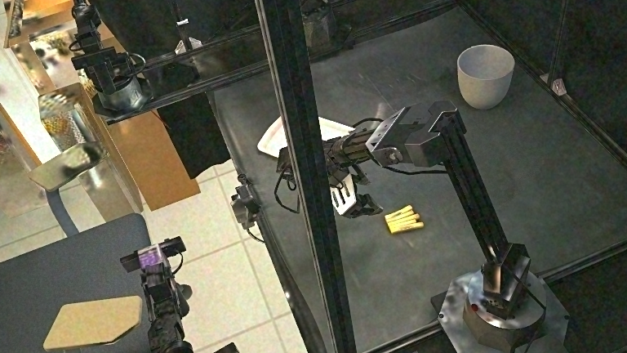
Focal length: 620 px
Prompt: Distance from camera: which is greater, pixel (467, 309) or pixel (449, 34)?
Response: pixel (449, 34)

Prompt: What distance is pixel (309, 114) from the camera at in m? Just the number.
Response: 0.38

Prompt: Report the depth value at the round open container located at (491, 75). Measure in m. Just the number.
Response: 1.47

